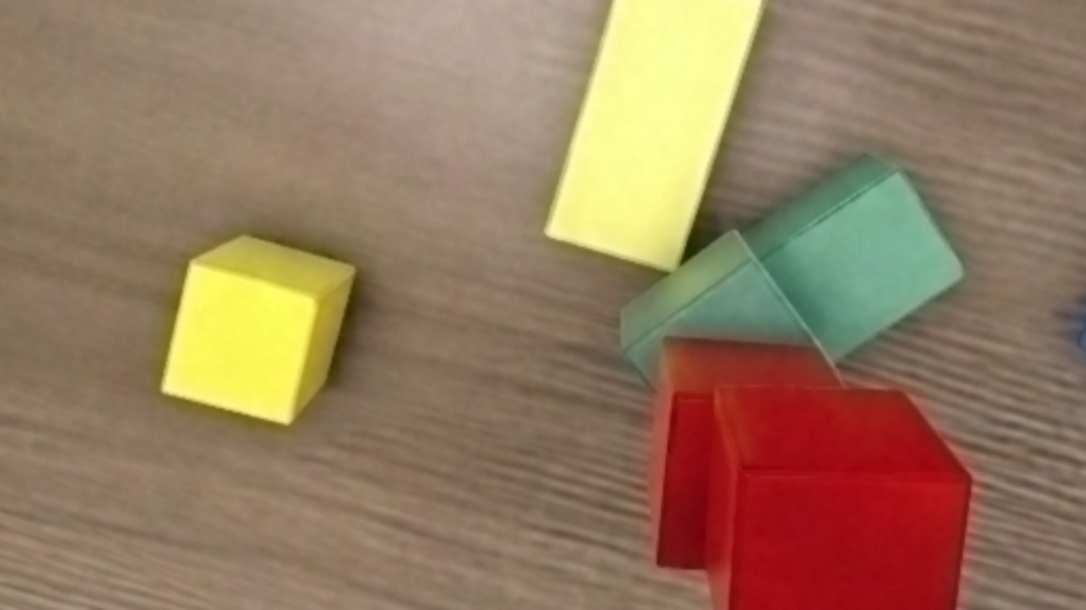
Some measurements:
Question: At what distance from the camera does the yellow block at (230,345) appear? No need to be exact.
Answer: Roughly 20 centimetres.

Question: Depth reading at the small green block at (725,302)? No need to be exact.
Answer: The camera is 17 centimetres from the small green block at (725,302).

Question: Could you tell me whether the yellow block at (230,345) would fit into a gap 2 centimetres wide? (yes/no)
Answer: No.

